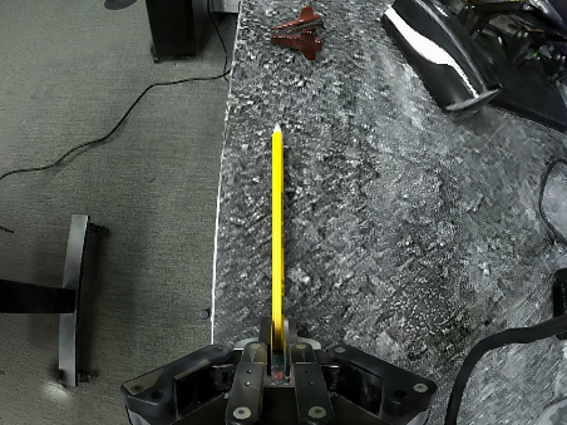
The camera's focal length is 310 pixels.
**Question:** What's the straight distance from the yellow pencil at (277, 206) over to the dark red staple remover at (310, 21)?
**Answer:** Straight line: 8.0 inches.

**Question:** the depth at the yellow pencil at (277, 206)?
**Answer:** 8.4 inches from the camera.

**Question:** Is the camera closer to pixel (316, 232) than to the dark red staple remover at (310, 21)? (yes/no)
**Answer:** yes

